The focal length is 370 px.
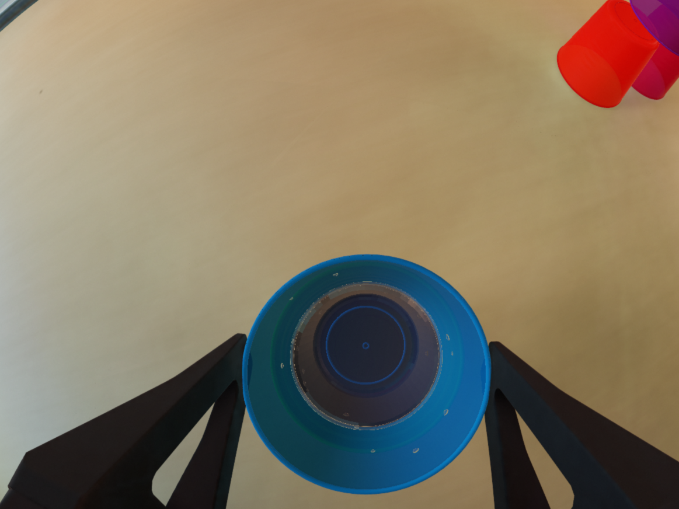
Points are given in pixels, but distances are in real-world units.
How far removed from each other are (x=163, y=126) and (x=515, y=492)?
332 millimetres

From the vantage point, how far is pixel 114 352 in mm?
246

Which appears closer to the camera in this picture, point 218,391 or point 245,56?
point 218,391

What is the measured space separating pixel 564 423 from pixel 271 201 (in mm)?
231

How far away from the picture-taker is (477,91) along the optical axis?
0.26 m

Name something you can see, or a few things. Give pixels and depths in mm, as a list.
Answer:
- orange red plastic cup [615,47]: 193 mm
- blue plastic cup [345,360]: 146 mm

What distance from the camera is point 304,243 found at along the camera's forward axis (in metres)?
0.25

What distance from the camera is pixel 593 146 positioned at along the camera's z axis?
0.25m

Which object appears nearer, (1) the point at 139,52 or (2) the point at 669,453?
(2) the point at 669,453

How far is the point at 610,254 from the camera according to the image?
0.23 metres

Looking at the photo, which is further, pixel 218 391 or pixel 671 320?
pixel 671 320

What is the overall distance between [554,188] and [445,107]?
105 millimetres

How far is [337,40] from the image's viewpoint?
0.28m

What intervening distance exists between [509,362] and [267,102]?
0.26m

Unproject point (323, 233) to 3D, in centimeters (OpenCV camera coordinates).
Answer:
(-1.1, -1.4, 25.0)

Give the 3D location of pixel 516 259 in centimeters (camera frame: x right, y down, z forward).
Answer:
(12.5, 0.3, 23.7)

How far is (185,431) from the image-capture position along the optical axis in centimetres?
6.9

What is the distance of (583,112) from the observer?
25.3cm
